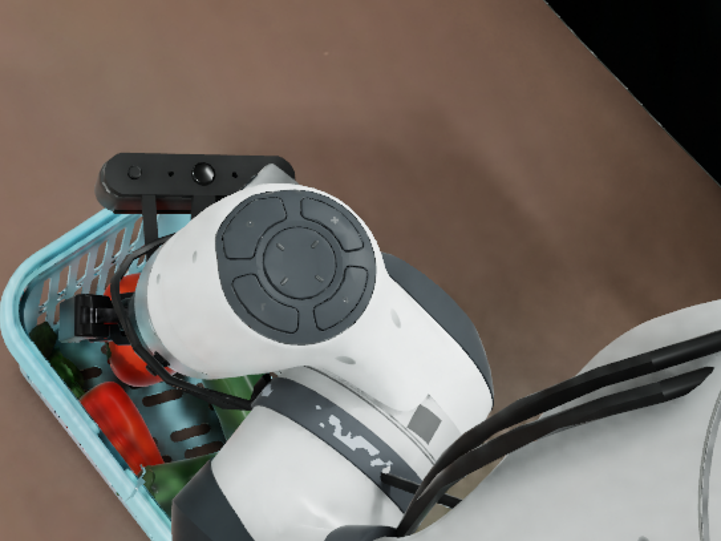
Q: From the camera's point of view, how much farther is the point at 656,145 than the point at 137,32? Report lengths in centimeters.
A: 17.9 cm
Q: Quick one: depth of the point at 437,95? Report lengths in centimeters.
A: 103.6 cm
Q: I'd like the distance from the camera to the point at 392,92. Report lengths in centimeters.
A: 101.7 cm
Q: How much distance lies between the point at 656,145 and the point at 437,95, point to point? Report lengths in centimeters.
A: 26.1 cm
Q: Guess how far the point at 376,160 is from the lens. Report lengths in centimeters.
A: 98.1 cm
